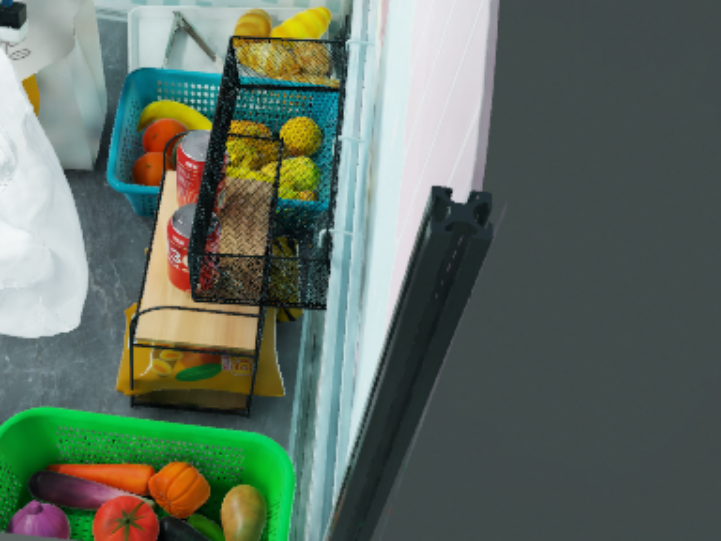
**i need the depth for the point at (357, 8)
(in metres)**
1.37

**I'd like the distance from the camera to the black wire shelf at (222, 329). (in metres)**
1.35

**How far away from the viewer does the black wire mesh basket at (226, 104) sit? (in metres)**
1.31

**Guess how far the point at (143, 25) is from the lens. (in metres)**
1.91

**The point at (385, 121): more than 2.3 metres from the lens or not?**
no

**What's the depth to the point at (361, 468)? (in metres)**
0.71

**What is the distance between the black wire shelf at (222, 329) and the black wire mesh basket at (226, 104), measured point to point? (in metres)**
0.28

